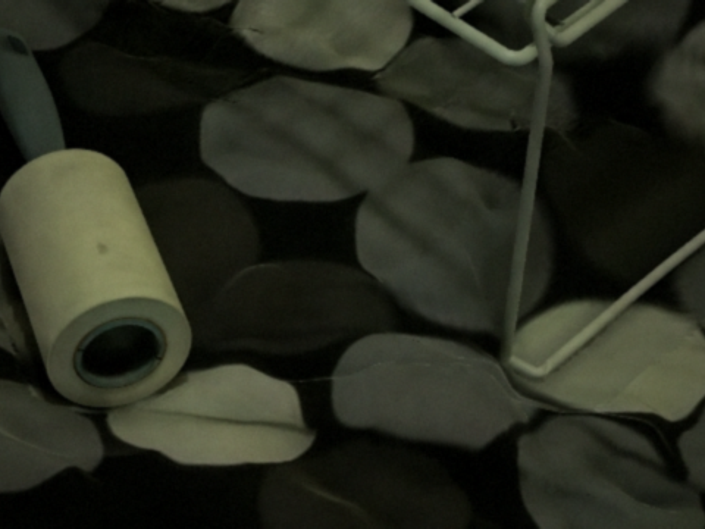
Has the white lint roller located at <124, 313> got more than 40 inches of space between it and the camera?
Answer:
no
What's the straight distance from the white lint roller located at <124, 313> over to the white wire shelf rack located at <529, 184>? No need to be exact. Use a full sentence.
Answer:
As the crow flies, the white lint roller located at <124, 313> to the white wire shelf rack located at <529, 184> is 7 inches.
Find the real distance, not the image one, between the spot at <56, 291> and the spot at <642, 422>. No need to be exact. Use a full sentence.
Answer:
The spot at <56, 291> and the spot at <642, 422> sit about 10 inches from each other.
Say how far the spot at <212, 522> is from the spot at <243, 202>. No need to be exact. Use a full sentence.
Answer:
A string stretched from the spot at <212, 522> to the spot at <243, 202> would measure 7 inches.
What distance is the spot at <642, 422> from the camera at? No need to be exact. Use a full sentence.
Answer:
From the look of it, the spot at <642, 422> is 31 inches from the camera.
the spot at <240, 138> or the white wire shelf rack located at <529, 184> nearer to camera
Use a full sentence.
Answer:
Weighing the spot at <240, 138> against the white wire shelf rack located at <529, 184> for camera distance, the nearer is the white wire shelf rack located at <529, 184>.
